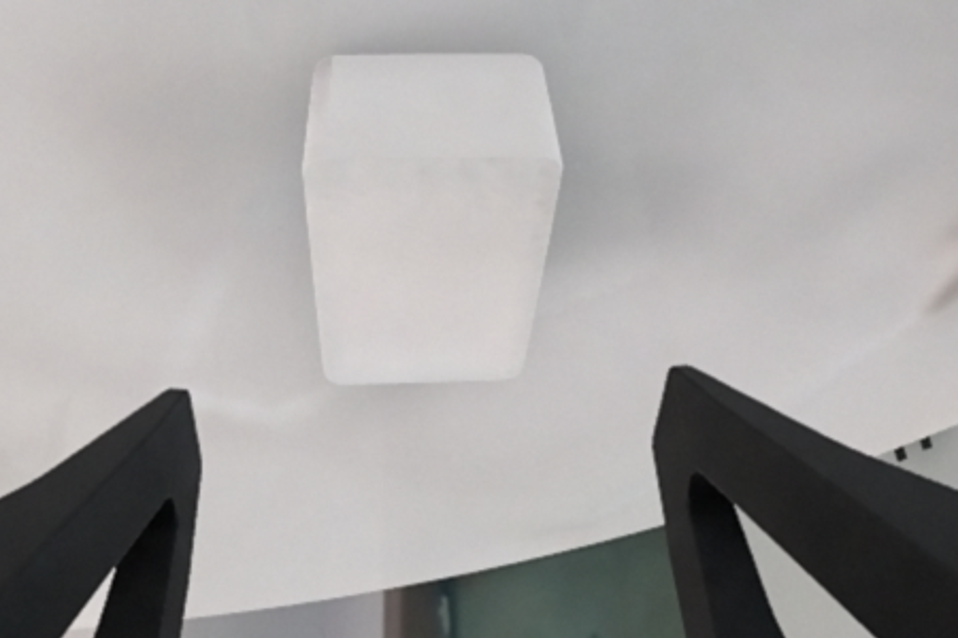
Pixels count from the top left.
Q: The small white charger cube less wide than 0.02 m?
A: no
